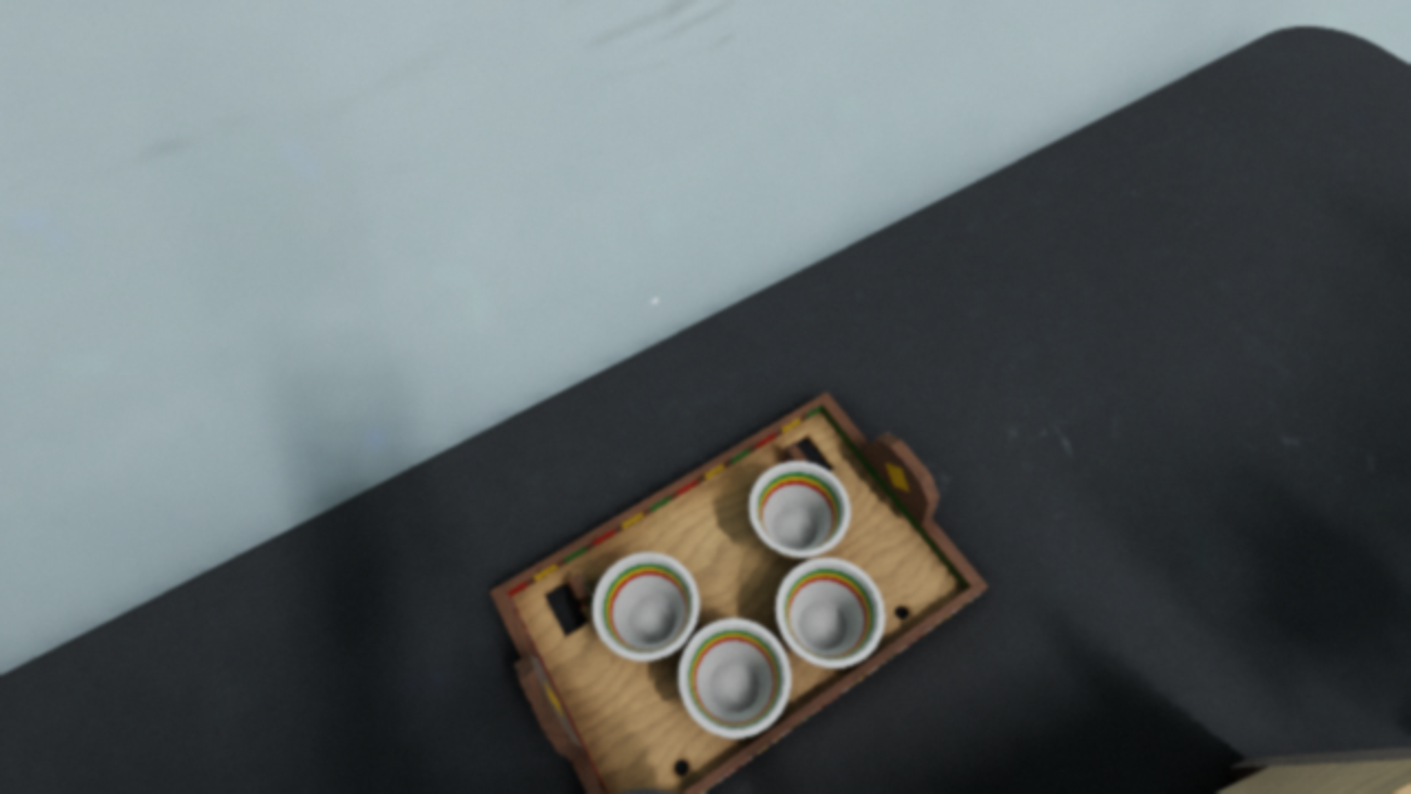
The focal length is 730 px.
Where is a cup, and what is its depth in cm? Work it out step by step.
Pixel: (803, 495)
Edge pixels: (765, 474), (835, 544)
Size in the image = sqrt((835 - 765)**2 + (544 - 474)**2) = 99 px
Real size ~ 3.9 cm
Distance = focal length * real size / size in the image = 730 * 3.9 / 99 = 28.8 cm
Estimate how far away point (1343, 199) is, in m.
0.40
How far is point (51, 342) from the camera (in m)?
0.22
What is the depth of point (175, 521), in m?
0.31
